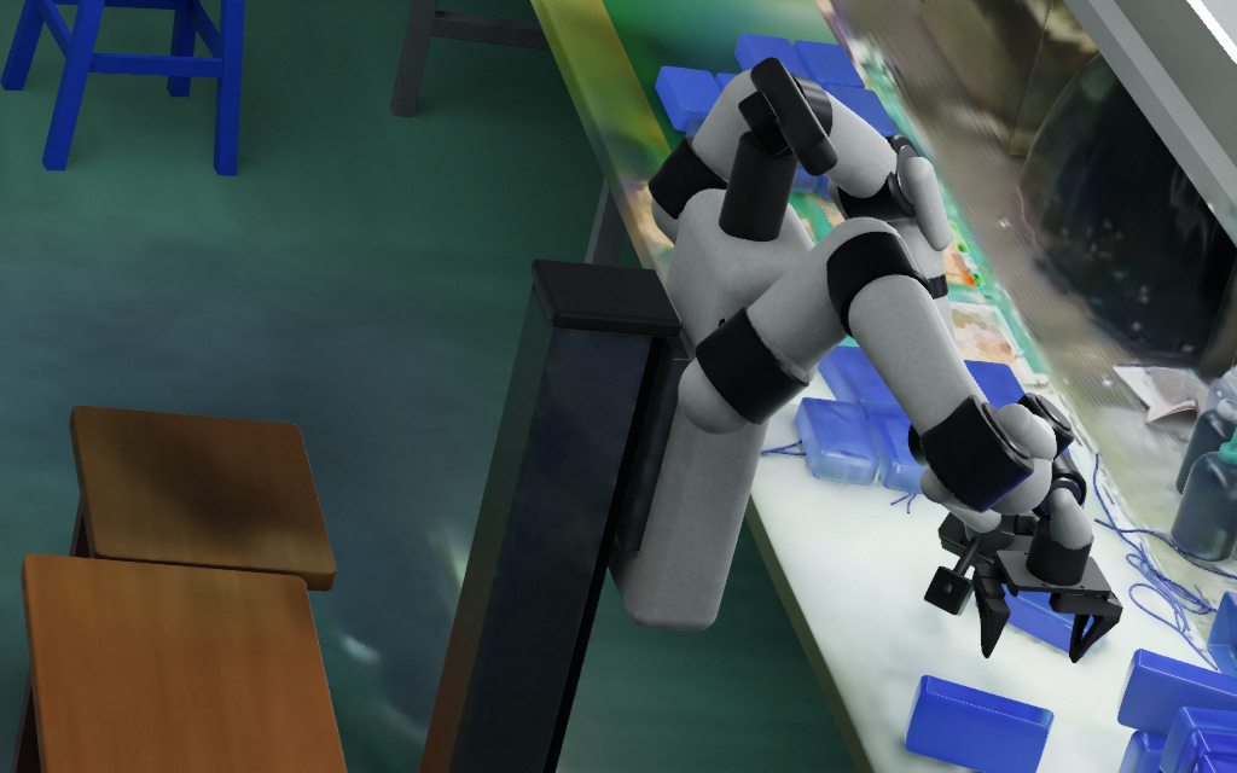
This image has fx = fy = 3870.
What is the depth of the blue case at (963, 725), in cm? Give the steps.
True size ≈ 14.2 cm
Opposite edges: (909, 710), (1044, 749)
Size in pixels = √((1044 - 909)² + (749 - 710)²) = 141 px
Depth = focal length · true size / size in pixels = 3870 · 14.2 / 141 = 389.7 cm
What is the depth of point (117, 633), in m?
4.43
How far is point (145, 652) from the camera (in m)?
4.41
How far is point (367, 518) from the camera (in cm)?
565.8
